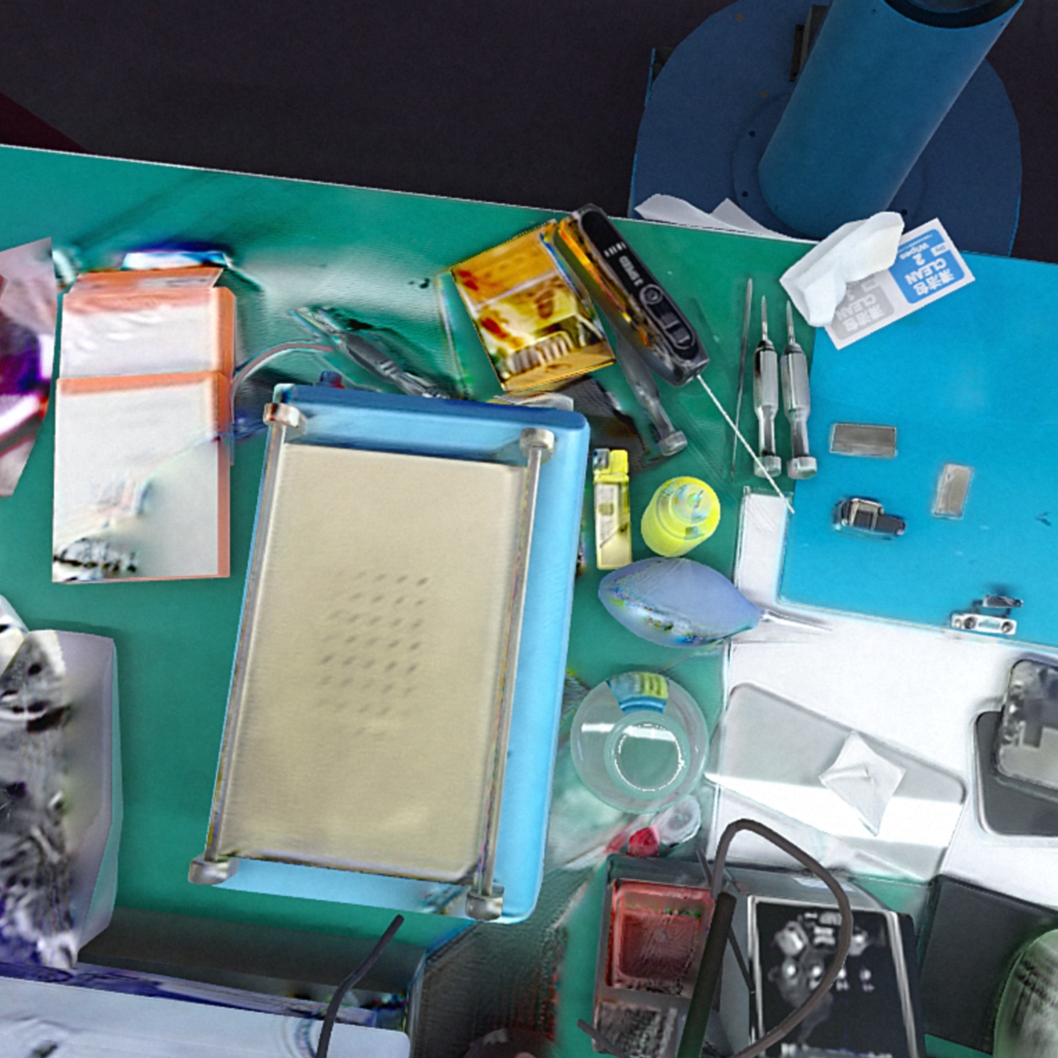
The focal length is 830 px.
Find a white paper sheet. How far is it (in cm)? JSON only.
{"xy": [849, 683], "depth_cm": 47.8}
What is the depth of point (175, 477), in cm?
47.6
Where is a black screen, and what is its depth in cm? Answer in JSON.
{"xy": [1026, 814], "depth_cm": 46.2}
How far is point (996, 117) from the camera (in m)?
1.114
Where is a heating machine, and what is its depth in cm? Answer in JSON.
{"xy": [429, 518], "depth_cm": 39.1}
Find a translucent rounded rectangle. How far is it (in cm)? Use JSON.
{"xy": [747, 760], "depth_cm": 47.4}
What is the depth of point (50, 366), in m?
0.517
